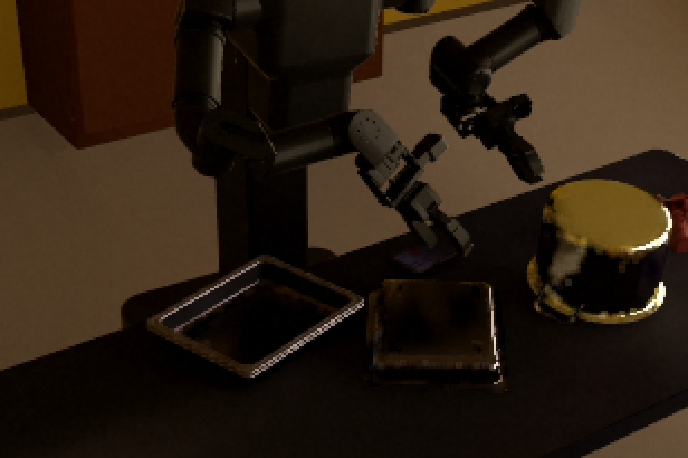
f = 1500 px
**the large cooking pot seen at [624, 269], width**
0.24 meters

**How far from the metal pan seen at [273, 327] is the large cooking pot seen at [624, 269]?**
0.67 meters

**what depth is the metal pan seen at [273, 327] at**
2.81 meters

**Range to the large cooking pot seen at [624, 269]?**
2.82 meters

